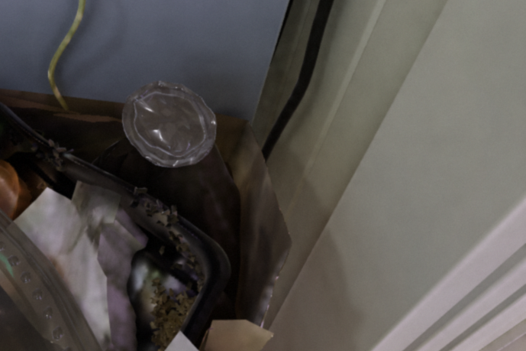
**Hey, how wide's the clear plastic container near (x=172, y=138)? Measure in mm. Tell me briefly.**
About 44 mm, judging by the image.

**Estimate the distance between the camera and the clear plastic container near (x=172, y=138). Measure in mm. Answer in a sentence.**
The depth is 297 mm.

